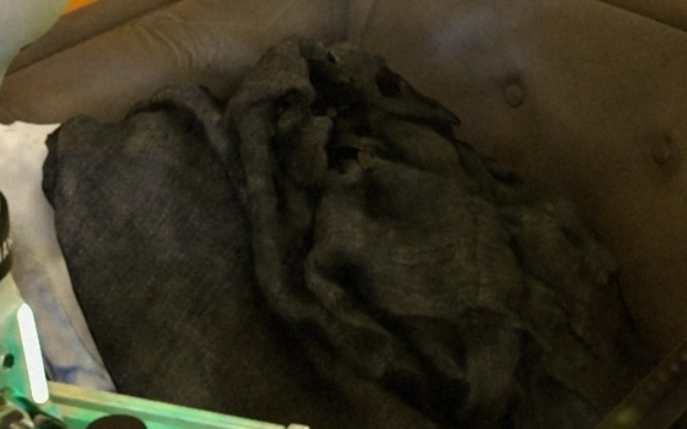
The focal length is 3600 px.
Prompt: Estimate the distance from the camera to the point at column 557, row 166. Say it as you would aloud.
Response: two hundred ninety-seven centimetres

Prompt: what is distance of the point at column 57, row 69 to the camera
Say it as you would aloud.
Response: two hundred ninety-eight centimetres

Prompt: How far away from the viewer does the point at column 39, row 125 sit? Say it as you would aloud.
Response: two hundred ninety centimetres

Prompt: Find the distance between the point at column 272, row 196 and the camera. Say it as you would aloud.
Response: two hundred seventy-three centimetres

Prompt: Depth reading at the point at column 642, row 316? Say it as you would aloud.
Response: two hundred ninety-two centimetres

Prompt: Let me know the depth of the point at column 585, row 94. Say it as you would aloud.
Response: two hundred ninety-six centimetres

